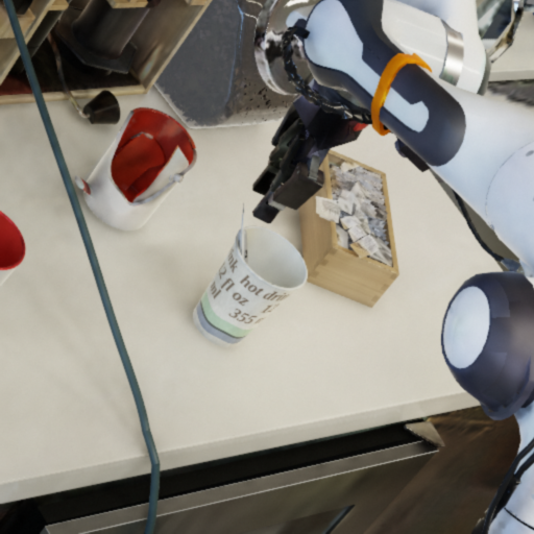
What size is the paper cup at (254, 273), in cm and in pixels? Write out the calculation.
True size ≈ 13.4 cm
Edges: (196, 326), (289, 242)
Size in pixels = √((289 − 196)² + (326 − 242)²) = 125 px
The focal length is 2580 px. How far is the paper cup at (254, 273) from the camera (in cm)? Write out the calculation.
Distance = focal length × true size ÷ size in pixels = 2580 × 13.4 ÷ 125 = 276.6 cm
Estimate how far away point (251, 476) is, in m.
2.733
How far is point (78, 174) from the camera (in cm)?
283.4
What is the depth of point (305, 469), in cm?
278.5
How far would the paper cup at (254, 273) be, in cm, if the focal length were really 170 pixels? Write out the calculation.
Distance = focal length × true size ÷ size in pixels = 170 × 13.4 ÷ 125 = 18.2 cm
